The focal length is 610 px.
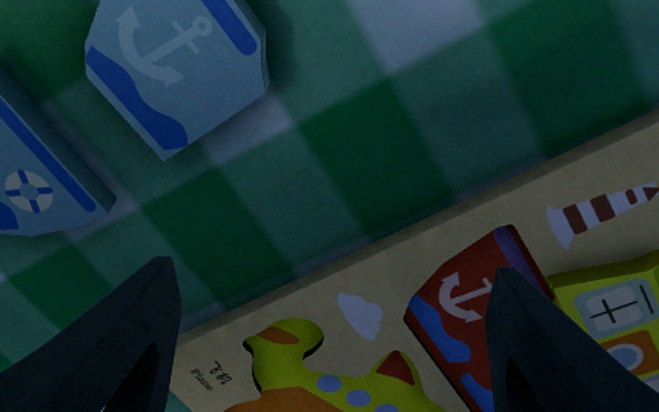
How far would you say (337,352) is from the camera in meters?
0.187

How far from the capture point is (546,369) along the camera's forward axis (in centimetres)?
8.2

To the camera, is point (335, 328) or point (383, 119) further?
point (335, 328)

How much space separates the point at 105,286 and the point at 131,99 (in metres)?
0.067

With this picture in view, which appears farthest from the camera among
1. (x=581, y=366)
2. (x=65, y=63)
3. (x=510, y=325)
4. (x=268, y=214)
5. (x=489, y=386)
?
(x=489, y=386)

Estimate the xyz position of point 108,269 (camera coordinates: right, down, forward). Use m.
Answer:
(-0.065, 0.019, 0.178)

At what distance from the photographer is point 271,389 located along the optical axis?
200 millimetres

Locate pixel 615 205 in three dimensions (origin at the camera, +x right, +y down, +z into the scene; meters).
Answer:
(0.072, 0.000, 0.157)

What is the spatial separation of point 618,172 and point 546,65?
0.108 ft

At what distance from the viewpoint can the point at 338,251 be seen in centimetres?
17.3

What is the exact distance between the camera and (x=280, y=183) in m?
0.162

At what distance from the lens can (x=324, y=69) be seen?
5.72 inches

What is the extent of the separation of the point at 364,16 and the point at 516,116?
0.148 ft

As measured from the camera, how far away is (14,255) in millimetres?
176

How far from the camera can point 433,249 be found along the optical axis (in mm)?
166

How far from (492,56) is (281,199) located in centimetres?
6.5

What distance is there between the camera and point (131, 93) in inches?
5.52

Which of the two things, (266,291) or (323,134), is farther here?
(266,291)

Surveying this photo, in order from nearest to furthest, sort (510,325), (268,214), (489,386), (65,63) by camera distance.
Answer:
(510,325), (65,63), (268,214), (489,386)

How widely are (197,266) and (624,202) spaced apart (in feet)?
0.382

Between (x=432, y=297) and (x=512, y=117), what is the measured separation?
0.057 metres

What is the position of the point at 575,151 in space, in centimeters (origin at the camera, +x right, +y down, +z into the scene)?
(6.1, -1.4, 15.4)

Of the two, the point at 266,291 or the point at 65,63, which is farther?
the point at 266,291
